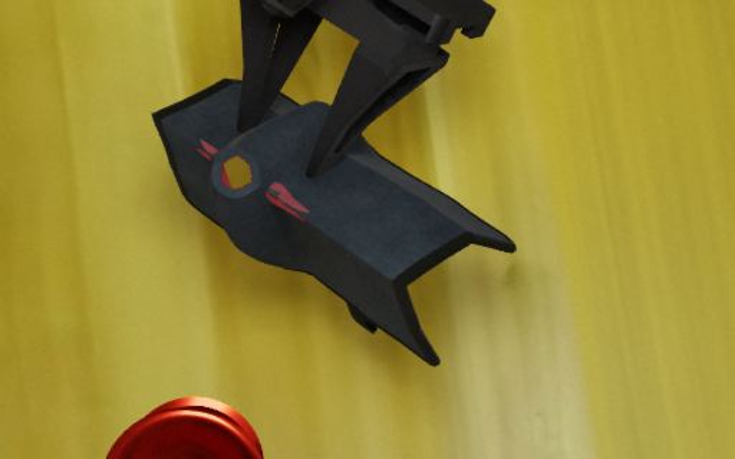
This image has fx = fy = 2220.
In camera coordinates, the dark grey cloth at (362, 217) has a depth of 98 centimeters.
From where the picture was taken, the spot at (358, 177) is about 101 centimeters away.
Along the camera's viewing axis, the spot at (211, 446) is 95 centimeters out.
